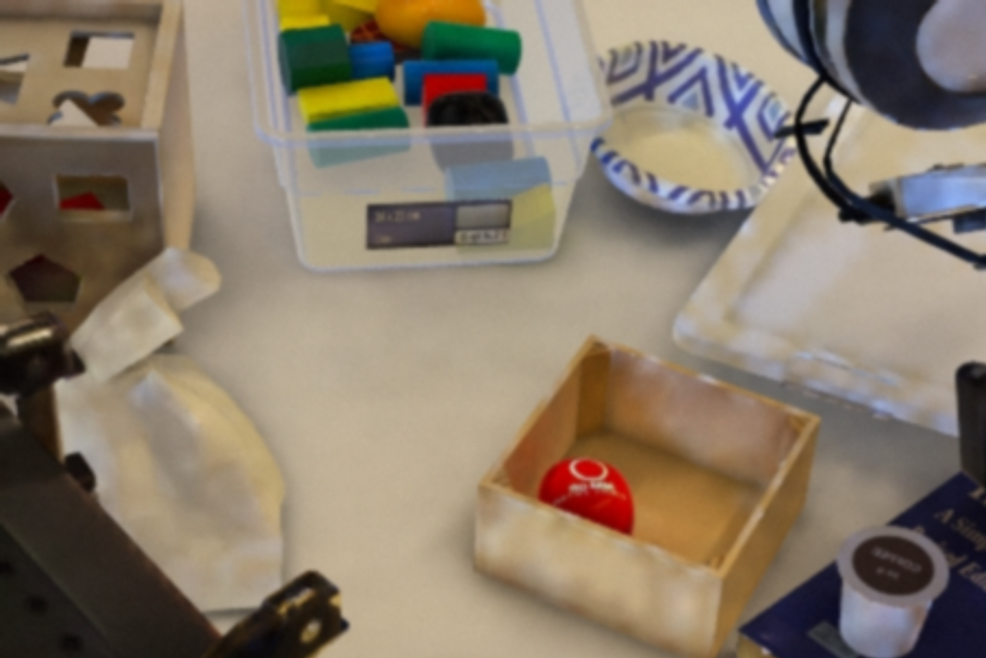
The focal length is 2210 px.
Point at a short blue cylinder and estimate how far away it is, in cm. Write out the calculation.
Location: (374, 64)
Edge pixels: (351, 62), (394, 62)
Apparent span = 394 - 351 = 43 px
True span ≈ 2.8 cm
Distance = focal length × true span / apparent span = 2210 × 2.8 / 43 = 143.9 cm
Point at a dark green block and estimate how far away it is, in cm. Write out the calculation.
Location: (298, 51)
Edge pixels: (279, 65), (349, 53)
Apparent span = √((349 - 279)² + (65 - 53)²) = 71 px
True span ≈ 4.8 cm
Distance = focal length × true span / apparent span = 2210 × 4.8 / 71 = 149.4 cm
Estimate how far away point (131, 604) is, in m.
0.903
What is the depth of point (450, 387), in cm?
123.3
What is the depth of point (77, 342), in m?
1.156
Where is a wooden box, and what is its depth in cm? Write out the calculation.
Location: (685, 591)
Edge pixels: (512, 440), (779, 548)
Apparent span = √((779 - 512)² + (548 - 440)²) = 288 px
True span ≈ 14.9 cm
Distance = focal length × true span / apparent span = 2210 × 14.9 / 288 = 114.3 cm
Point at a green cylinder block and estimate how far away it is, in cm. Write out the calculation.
Location: (465, 38)
Edge pixels: (421, 38), (520, 55)
Apparent span = √((520 - 421)² + (55 - 38)²) = 100 px
True span ≈ 6.5 cm
Distance = focal length × true span / apparent span = 2210 × 6.5 / 100 = 143.7 cm
